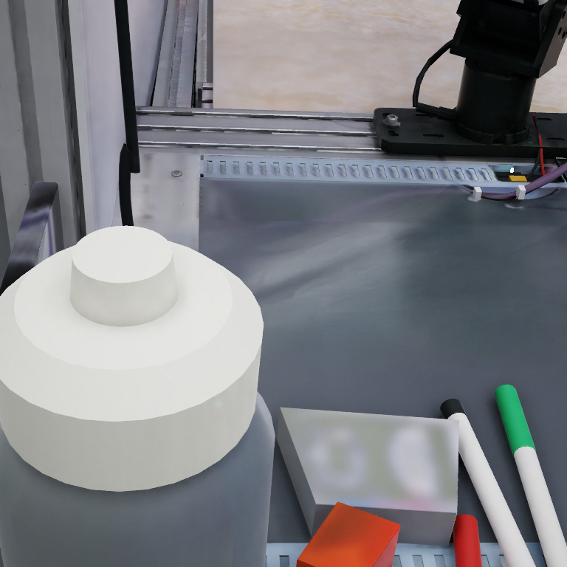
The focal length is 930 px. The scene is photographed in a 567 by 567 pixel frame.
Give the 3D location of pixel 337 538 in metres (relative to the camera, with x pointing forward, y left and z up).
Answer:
(0.426, -0.025, -0.117)

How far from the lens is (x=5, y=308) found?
307mm

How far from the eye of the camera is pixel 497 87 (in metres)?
0.770

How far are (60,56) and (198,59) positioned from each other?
0.503m

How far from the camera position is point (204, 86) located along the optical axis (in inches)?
36.37

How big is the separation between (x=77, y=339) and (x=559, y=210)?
1.756 ft

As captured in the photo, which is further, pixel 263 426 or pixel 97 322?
pixel 263 426

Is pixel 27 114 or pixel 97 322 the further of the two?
pixel 27 114

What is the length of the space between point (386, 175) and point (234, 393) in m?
0.494

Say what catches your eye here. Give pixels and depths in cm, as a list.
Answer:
- white marker [509, 532]: 46.0 cm

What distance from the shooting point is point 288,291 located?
2.064ft

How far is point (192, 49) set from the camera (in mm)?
1066

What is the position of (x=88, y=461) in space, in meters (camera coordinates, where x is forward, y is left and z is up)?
(0.291, 0.061, -0.056)

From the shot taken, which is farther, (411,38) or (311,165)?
(411,38)

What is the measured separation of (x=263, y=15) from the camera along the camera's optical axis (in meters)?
1.060

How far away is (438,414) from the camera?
21.32 inches

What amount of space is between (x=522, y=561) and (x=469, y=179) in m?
0.393

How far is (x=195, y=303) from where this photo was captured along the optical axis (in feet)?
1.009
